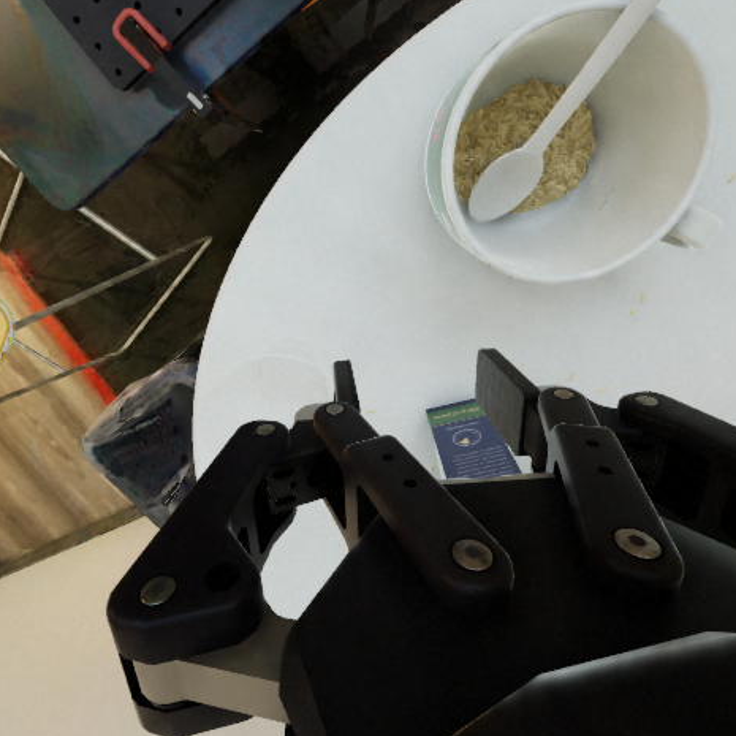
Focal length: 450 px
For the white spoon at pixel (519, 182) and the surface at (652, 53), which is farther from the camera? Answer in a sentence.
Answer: Of the white spoon at pixel (519, 182) and the surface at (652, 53), the one farther from the camera is the white spoon at pixel (519, 182).
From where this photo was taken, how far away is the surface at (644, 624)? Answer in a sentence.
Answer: Seen from the camera, the surface at (644, 624) lies at a depth of 6.9 centimetres.
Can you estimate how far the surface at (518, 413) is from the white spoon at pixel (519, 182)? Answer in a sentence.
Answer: The distance separating the white spoon at pixel (519, 182) and the surface at (518, 413) is roughly 17.9 centimetres.
